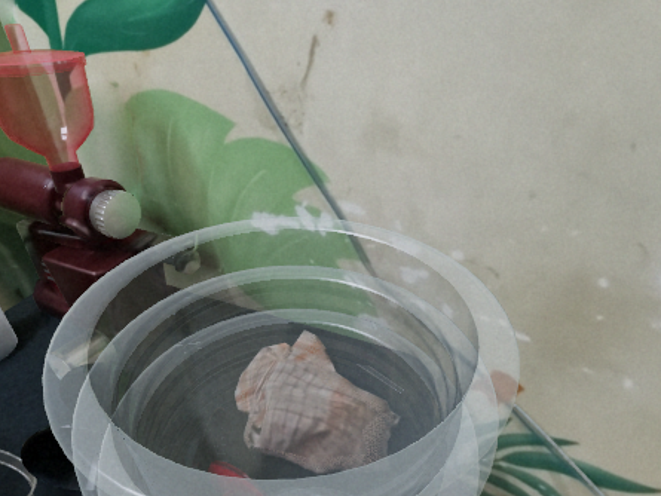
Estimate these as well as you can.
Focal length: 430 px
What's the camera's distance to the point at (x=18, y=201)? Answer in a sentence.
The camera depth at the point at (x=18, y=201) is 497 millimeters.
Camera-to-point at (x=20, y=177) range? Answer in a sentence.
Looking through the camera, the point at (x=20, y=177) is about 498 millimeters away.
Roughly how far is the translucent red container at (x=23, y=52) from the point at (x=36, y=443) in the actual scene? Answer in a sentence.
Measured point to point, the translucent red container at (x=23, y=52) and the point at (x=36, y=443) are 364 millimeters apart.
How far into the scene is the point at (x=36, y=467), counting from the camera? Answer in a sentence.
The z-distance from the camera to the point at (x=36, y=467) is 355 millimeters.
